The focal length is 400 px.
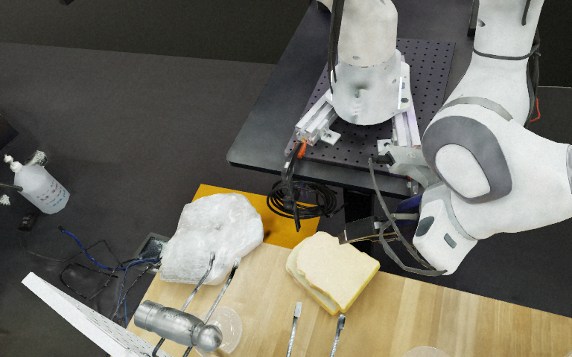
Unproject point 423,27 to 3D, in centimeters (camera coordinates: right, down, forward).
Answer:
(38.2, -42.0, 110.8)

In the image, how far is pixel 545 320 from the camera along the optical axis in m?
0.642

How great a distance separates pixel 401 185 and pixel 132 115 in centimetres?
193.4

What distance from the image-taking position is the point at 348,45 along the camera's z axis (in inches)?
28.28

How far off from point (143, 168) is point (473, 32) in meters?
1.625

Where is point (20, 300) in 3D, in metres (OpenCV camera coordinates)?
(-1.134, 0.523, 1.701)

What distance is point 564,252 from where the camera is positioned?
1.430 meters

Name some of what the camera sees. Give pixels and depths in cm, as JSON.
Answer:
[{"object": "hammer", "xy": [180, 329], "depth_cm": 34.4}, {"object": "peg board", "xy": [83, 315], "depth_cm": 33.6}]

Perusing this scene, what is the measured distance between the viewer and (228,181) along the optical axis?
190.3 centimetres

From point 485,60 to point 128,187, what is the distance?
183.6 centimetres

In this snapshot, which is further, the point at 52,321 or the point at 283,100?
the point at 52,321

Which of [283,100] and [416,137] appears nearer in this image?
[416,137]

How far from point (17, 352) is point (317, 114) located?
5.068 ft

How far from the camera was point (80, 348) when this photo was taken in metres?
1.527

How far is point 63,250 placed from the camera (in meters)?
1.824

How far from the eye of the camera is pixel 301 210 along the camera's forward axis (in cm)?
104.3

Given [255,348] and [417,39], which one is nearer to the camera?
[255,348]

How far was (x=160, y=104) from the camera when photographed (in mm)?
2347
